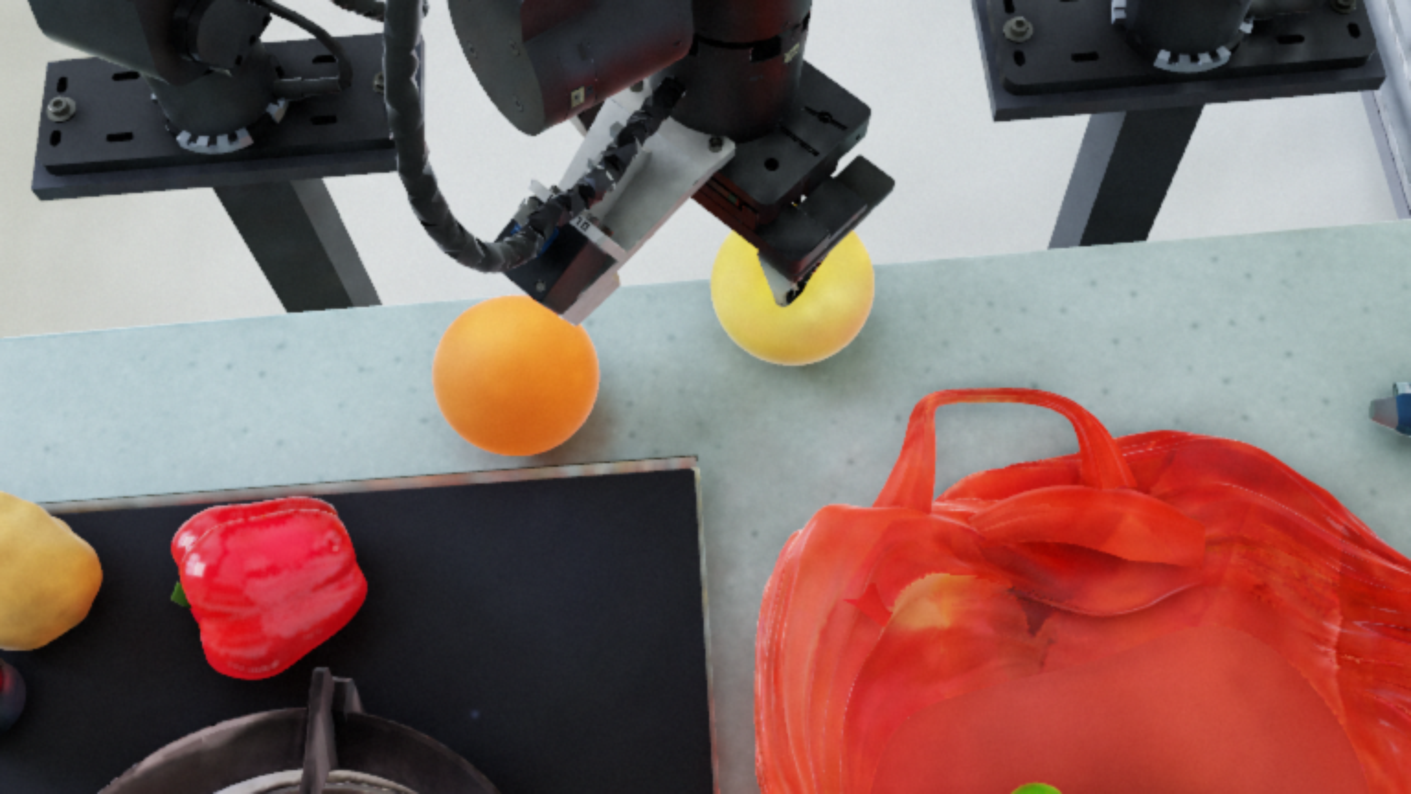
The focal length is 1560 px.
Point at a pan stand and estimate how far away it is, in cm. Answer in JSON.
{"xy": [337, 723], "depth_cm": 66.8}
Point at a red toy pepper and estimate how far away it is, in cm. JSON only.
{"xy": [269, 552], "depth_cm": 68.5}
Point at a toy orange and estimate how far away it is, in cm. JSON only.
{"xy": [500, 372], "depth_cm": 71.4}
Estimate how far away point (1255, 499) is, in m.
0.72
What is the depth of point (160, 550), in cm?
74.8
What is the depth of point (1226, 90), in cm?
83.8
